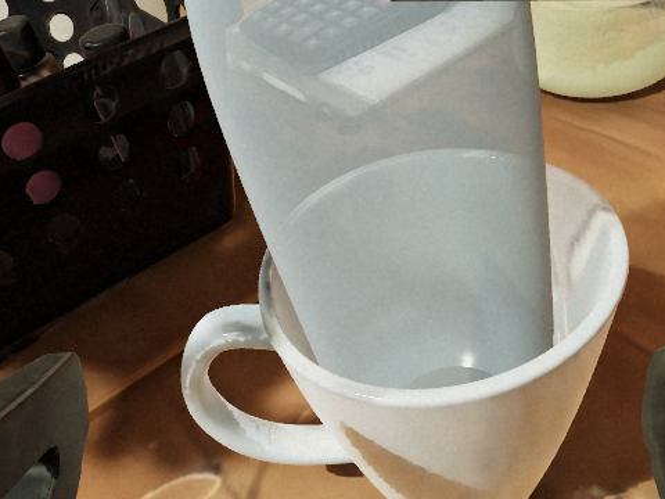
I'm trying to figure out if pixel <349, 452> or pixel <74, 359> is closer to the camera. Which? Answer: pixel <74, 359>
Is pixel <42, 160> farther from the camera than pixel <522, 431>, or is it the other way around? Answer: pixel <42, 160>
Which sits in front relative to the camera, pixel <553, 282> or pixel <384, 404>? Answer: pixel <384, 404>
How far is pixel <169, 248> from me, looking through this camera? Answer: 32.3 cm
Not the pixel distance, the real one: how far is pixel <349, 452> from pixel <42, 160>? Answer: 16.5 cm
